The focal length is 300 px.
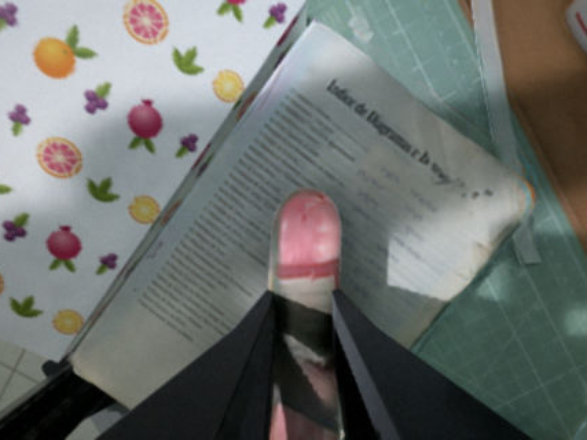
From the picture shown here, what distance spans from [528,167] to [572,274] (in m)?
0.078

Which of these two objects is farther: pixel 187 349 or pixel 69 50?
pixel 187 349

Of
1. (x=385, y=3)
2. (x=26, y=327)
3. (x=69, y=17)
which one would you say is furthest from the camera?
(x=385, y=3)

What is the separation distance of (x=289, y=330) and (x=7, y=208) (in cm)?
14.1

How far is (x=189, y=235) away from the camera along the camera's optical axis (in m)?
0.149

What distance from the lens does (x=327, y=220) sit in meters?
0.104

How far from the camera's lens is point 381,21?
193 millimetres

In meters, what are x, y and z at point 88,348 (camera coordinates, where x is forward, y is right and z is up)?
(0.156, -0.106, -0.066)

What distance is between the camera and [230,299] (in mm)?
151

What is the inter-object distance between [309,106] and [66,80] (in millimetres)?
107

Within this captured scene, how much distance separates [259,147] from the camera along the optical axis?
0.477 ft

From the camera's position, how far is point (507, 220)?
0.141 metres

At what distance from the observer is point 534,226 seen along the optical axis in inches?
7.95

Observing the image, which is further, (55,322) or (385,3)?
(385,3)

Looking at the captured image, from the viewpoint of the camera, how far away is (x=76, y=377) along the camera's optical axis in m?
0.609

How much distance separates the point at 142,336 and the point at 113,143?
9.5 cm

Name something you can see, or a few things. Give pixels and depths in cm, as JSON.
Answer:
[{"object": "long whitish strip", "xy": [487, 44], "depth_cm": 19.3}]

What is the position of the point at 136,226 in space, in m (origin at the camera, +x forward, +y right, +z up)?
(0.150, -0.078, -0.003)
